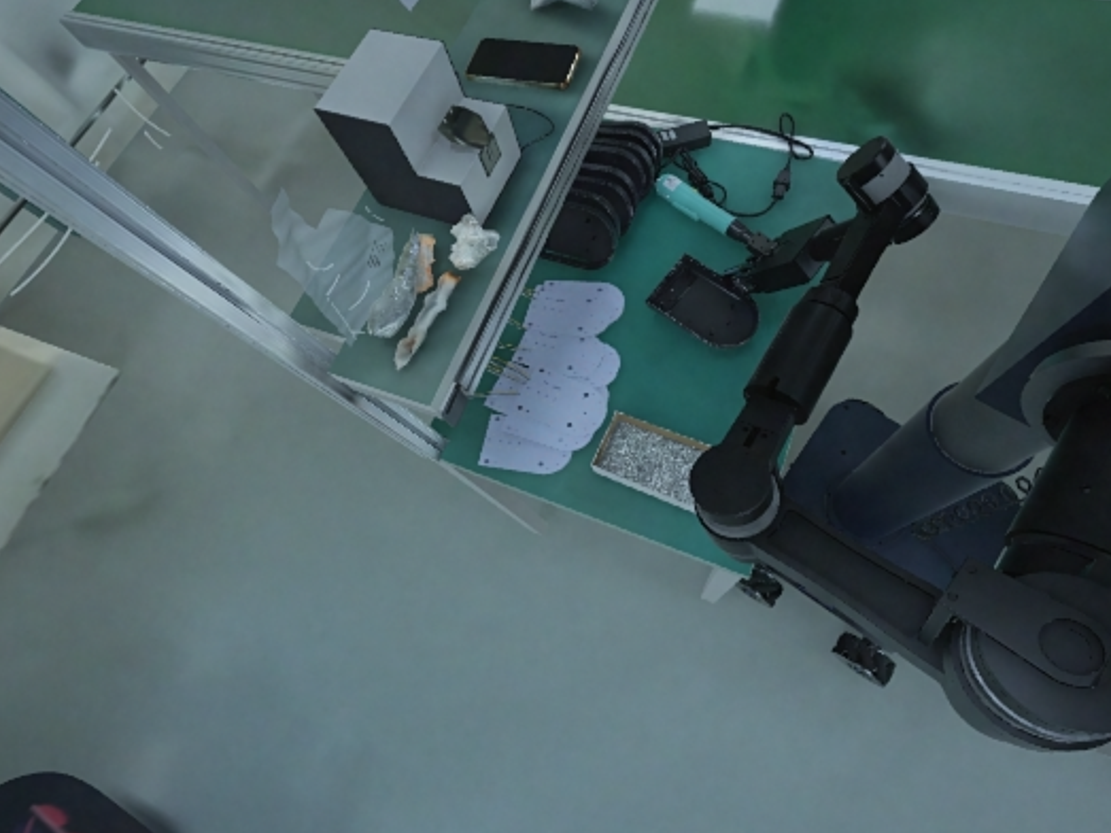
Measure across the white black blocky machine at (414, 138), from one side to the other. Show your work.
Actual size ≈ 15.9 cm
Edges: (367, 186), (463, 91)
Size in the image = sqrt((463 - 367)^2 + (186 - 91)^2) = 135 px
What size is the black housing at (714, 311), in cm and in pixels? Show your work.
Actual size ≈ 18.0 cm
Edges: (665, 278), (751, 336)
Size in the image = sqrt((751 - 665)^2 + (336 - 278)^2) = 104 px
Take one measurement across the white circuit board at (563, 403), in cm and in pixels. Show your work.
Actual size ≈ 15.3 cm
Edges: (524, 386), (603, 421)
Size in the image = sqrt((603 - 524)^2 + (421 - 386)^2) = 86 px
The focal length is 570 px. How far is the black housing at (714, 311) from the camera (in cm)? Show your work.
Depth = focal length * actual size / size in the image = 570 * 18.0 / 104 = 98.7 cm
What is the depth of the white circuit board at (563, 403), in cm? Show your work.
Depth = focal length * actual size / size in the image = 570 * 15.3 / 86 = 101.4 cm
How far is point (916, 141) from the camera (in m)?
1.092
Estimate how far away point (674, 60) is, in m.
1.244
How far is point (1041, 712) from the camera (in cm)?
30.7
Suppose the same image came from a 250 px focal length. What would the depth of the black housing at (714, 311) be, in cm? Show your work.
Depth = focal length * actual size / size in the image = 250 * 18.0 / 104 = 43.3 cm
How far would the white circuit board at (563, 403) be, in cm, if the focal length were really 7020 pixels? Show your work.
Depth = focal length * actual size / size in the image = 7020 * 15.3 / 86 = 1248.9 cm
